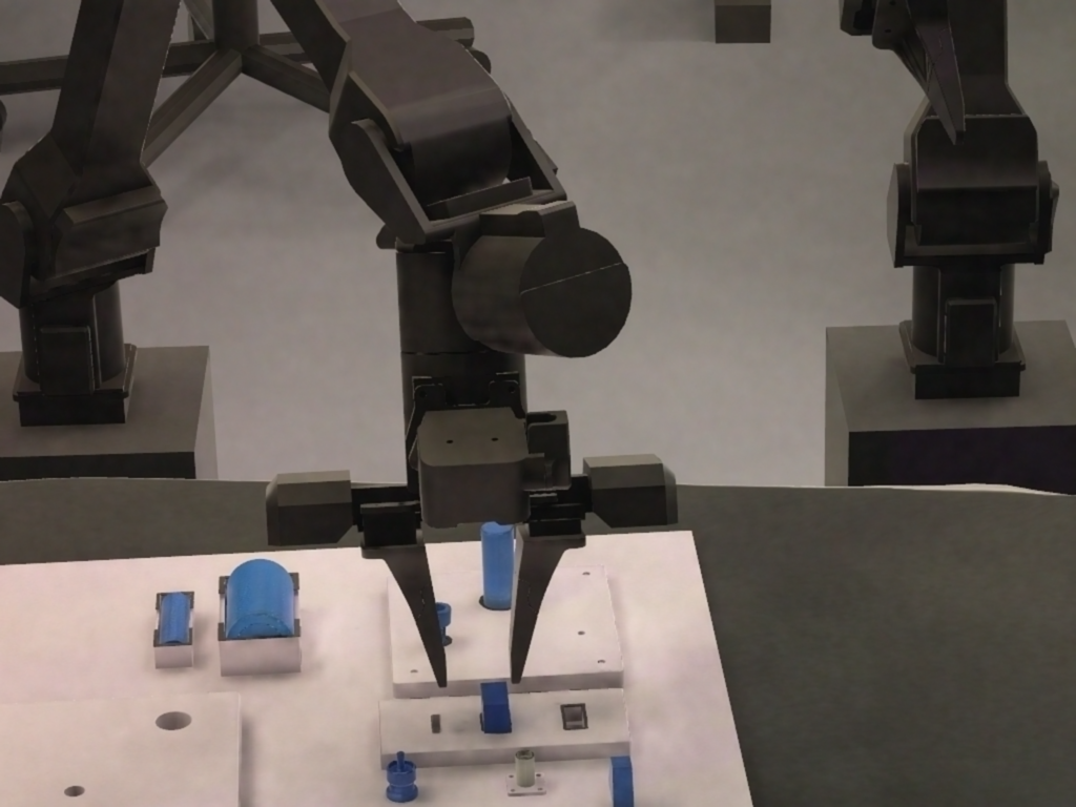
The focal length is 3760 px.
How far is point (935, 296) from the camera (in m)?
2.086
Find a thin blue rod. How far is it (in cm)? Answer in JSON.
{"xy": [178, 604], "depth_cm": 185.7}
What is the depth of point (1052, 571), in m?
1.911
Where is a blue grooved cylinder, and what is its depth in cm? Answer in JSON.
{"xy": [401, 776], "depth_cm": 170.5}
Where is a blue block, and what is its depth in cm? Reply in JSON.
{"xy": [617, 782], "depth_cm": 168.3}
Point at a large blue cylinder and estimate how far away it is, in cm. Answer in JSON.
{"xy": [250, 582], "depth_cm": 183.8}
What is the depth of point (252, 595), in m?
1.826
